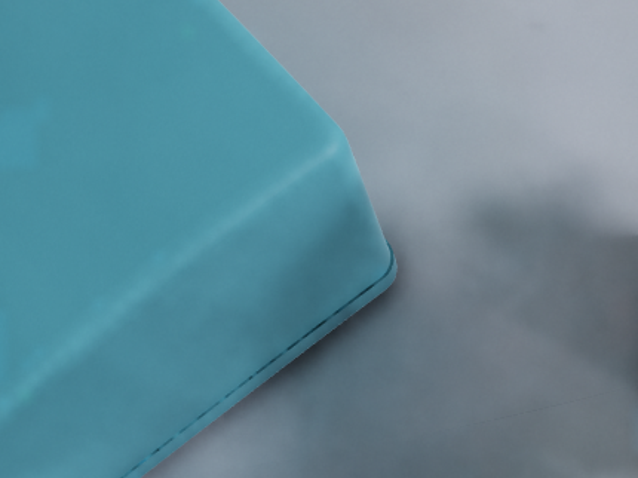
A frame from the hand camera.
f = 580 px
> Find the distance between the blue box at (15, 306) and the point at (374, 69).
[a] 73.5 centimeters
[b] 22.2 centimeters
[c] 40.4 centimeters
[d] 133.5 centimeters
[b] 22.2 centimeters
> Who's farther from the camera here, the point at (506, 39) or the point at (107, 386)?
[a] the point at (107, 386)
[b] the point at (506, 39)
[b] the point at (506, 39)
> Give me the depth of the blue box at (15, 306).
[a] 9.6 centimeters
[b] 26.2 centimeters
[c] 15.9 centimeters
[c] 15.9 centimeters
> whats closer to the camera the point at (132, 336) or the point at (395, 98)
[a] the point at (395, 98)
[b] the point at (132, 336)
[b] the point at (132, 336)
